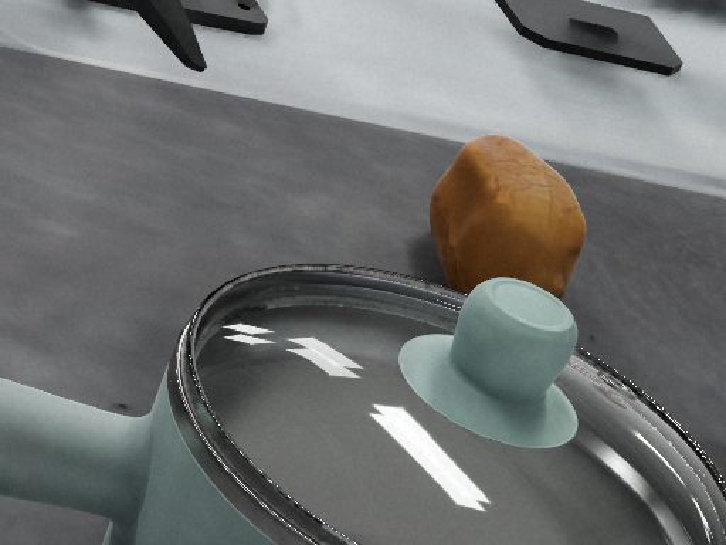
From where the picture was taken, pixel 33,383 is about 74.6 centimeters away.
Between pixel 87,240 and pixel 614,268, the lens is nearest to pixel 87,240.
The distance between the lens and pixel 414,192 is 98.7 centimeters.
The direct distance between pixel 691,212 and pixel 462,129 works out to 11.3 centimeters.
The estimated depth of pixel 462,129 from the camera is 106.6 centimeters.
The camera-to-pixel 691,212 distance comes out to 108.6 centimeters.
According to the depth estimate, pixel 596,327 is 94.0 centimeters from the camera.
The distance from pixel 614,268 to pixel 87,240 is 25.5 centimeters.
